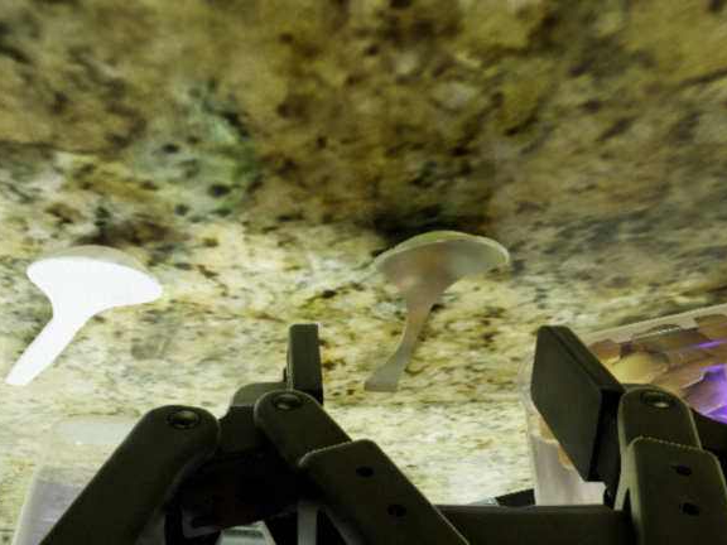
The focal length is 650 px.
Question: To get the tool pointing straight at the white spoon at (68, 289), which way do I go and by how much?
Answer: It needs 10.4 centimeters to the left and 0.5 centimeters up.

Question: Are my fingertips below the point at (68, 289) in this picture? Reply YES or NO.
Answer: YES.

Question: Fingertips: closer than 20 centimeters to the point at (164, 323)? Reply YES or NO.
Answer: YES

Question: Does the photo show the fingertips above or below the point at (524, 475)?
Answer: In the photo, the fingertips are above the point at (524, 475).

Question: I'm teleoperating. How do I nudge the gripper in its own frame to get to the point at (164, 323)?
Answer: Measured from the fingertips in the gripper's frame, the point at (164, 323) lies 8.2 centimeters to the left, 1.9 centimeters down and 6.7 centimeters forward.

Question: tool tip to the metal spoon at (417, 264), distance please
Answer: About 3.0 centimeters from the metal spoon at (417, 264).

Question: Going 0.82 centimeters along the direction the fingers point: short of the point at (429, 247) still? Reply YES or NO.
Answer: YES

